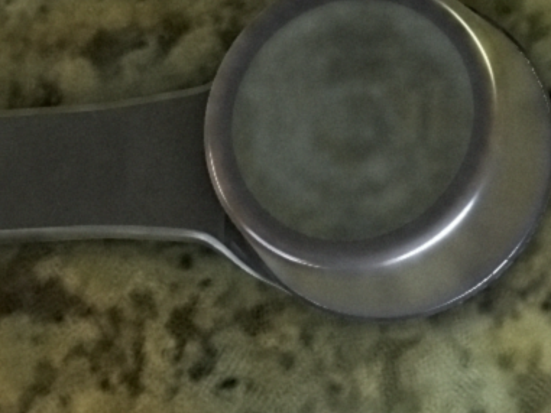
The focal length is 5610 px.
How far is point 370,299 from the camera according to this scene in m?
0.962

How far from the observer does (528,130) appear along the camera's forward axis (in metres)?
0.959

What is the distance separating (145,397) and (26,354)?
2.4cm

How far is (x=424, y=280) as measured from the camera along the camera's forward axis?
3.140ft

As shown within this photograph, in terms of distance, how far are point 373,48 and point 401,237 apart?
0.034 m

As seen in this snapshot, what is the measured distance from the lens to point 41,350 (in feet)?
3.258

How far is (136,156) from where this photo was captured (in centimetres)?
98.9

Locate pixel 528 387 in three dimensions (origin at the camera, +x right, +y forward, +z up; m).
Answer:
(0.043, 0.962, -0.031)

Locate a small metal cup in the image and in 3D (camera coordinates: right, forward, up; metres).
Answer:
(323, 124), at (0.008, 0.957, 0.014)

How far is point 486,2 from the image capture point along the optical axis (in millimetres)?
982

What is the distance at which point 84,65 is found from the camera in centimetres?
100.4

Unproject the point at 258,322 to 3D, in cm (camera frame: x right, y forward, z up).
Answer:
(-0.3, 98.1, -2.0)

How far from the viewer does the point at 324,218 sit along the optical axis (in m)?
0.952
